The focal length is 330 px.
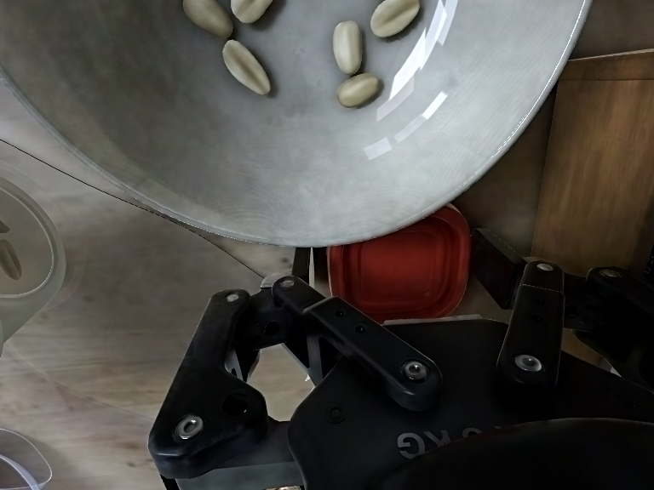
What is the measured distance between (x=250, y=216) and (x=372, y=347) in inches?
2.35

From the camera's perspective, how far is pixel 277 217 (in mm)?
114

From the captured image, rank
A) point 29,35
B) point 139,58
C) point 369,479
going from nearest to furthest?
1. point 369,479
2. point 29,35
3. point 139,58

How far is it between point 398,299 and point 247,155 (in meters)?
0.101

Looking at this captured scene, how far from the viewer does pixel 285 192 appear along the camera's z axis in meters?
0.122

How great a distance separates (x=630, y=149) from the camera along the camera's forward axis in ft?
0.348

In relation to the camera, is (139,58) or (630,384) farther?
(139,58)

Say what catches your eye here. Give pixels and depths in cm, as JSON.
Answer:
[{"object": "peanut", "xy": [343, 44], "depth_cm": 11.5}]

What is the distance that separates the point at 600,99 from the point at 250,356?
0.498ft

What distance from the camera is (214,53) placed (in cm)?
11.9

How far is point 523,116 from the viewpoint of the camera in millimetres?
91

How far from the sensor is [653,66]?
0.313ft

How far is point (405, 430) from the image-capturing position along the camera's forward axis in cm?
6.8

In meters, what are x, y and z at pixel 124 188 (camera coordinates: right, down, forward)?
(-0.060, -0.017, 0.099)

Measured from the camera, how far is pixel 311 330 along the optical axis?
9.9cm

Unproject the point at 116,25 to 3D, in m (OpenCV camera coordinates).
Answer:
(-0.069, -0.072, 0.108)

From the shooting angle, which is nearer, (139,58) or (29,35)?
(29,35)

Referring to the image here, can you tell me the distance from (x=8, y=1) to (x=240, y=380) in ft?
0.383
